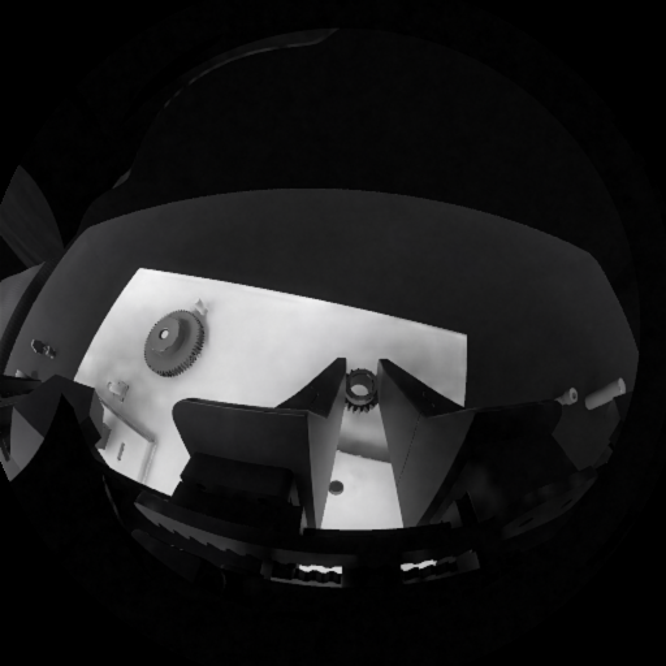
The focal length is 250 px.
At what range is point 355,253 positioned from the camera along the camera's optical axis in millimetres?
244

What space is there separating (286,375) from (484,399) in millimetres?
155

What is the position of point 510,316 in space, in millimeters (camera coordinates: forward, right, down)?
(202, 178, -16)

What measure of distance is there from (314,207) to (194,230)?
17.0 centimetres

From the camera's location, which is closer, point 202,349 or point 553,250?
point 202,349

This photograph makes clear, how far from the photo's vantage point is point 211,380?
17.1 cm

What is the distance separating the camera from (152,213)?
0.335m

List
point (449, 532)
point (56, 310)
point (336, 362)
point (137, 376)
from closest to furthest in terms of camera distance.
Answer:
point (449, 532) < point (336, 362) < point (137, 376) < point (56, 310)

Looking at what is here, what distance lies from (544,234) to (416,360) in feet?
1.200

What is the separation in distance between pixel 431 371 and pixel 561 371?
156 mm

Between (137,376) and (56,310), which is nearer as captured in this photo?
(137,376)

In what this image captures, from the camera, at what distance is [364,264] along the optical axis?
23.6 centimetres

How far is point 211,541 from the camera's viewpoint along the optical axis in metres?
0.028

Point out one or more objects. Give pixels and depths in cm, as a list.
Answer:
- cylinder peg [604,392]: 12.5 cm
- small gear [359,376]: 11.5 cm
- large gray gear [181,333]: 17.5 cm

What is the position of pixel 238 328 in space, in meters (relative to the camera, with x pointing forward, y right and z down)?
(0.194, -0.078, -0.004)

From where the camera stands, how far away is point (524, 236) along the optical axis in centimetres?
27.5

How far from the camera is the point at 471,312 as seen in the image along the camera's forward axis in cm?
20.5

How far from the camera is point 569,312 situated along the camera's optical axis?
0.204 meters
